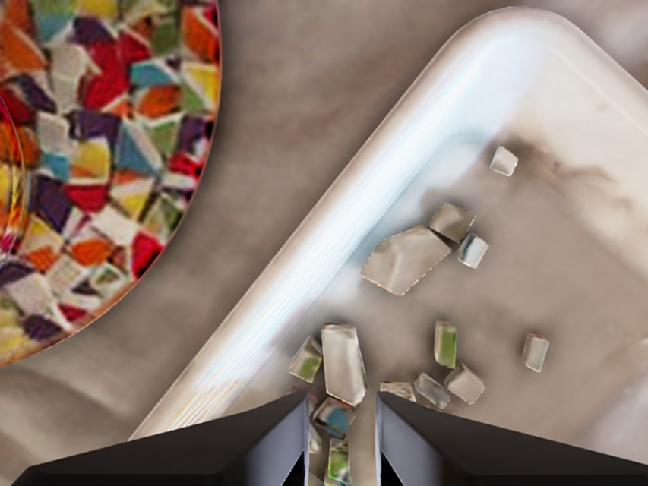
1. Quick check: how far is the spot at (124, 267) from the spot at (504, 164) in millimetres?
120
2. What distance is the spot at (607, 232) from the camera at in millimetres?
176
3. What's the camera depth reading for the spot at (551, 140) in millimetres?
164
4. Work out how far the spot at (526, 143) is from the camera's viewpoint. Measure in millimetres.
169
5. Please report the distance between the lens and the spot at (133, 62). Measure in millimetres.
162
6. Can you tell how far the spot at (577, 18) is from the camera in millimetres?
168
